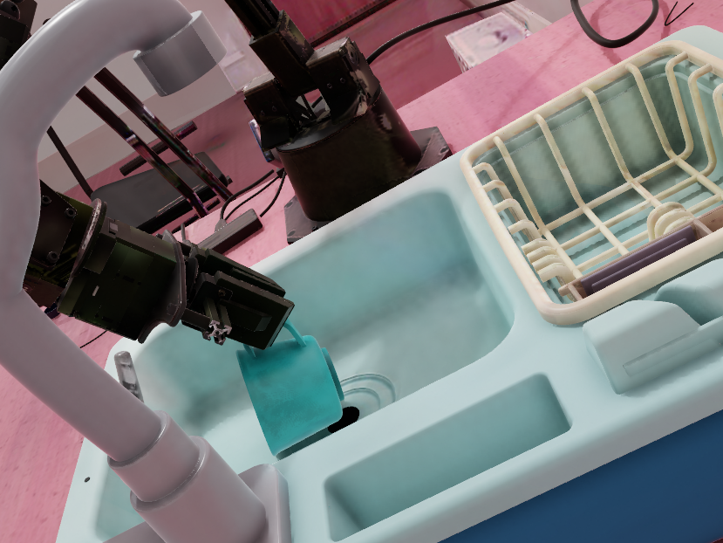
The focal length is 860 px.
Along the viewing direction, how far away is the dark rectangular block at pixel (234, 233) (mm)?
802 millimeters.
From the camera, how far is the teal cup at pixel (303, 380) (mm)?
446 millimeters.
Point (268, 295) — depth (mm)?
430 millimeters.
